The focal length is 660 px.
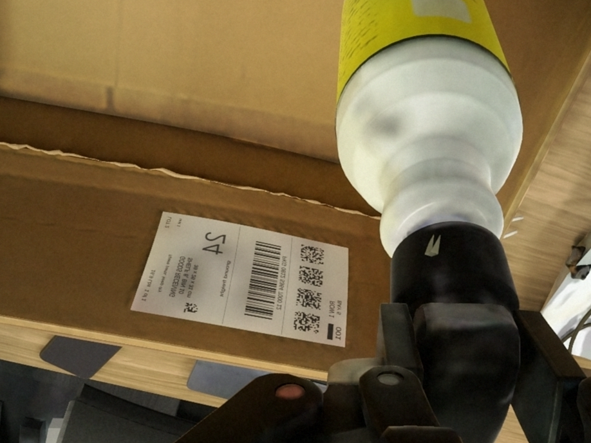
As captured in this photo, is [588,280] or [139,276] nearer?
[139,276]

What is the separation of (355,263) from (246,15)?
22.5cm

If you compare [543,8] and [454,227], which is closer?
[454,227]

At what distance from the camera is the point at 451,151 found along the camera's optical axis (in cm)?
19.9

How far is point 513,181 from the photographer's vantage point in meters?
0.35

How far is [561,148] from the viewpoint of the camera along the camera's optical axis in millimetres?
624

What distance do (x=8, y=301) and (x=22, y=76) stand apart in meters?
0.26

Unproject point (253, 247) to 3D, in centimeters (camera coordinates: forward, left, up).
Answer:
(52.0, 3.2, -2.0)

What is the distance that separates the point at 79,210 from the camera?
52.3cm

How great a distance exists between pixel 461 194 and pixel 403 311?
4.4 cm

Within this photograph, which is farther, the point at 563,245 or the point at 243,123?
the point at 563,245

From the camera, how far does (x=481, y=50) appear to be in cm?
22.3

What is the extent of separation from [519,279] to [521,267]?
19mm

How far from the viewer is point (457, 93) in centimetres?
20.6

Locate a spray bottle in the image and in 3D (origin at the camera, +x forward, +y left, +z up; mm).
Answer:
[445,135], at (204, -47, 27)

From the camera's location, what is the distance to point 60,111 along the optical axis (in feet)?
2.05

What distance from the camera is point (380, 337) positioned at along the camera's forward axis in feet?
0.52

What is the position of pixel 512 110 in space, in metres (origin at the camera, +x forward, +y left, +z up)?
(0.217, -0.073, 0.037)
